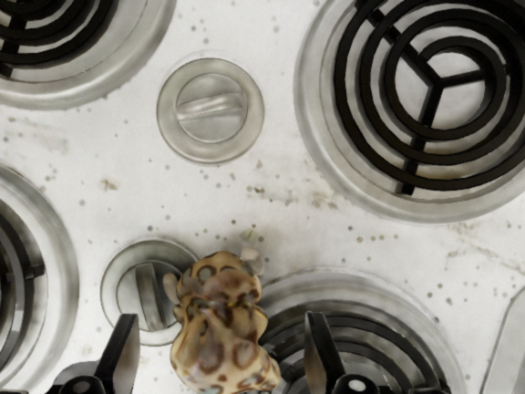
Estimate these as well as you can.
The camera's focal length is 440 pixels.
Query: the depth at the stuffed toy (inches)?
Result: ~7.3 inches
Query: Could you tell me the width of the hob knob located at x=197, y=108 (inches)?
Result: ~1.4 inches
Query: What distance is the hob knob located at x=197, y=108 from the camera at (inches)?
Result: ~8.0 inches
